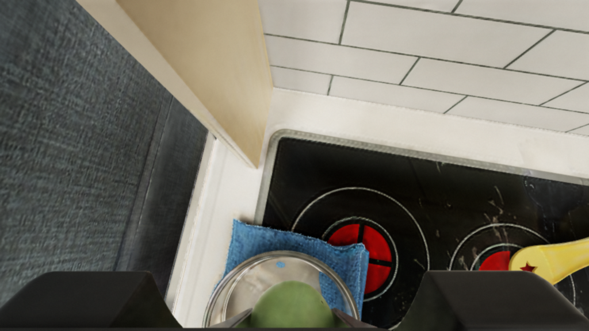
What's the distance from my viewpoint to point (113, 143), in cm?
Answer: Approximately 24.5cm.
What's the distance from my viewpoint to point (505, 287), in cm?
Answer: Approximately 4.6cm.
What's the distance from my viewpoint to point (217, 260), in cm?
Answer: Approximately 22.8cm.
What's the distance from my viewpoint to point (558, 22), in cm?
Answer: Approximately 13.5cm.
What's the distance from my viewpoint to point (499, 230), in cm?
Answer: Approximately 22.4cm.
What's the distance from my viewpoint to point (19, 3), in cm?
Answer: Approximately 15.5cm.
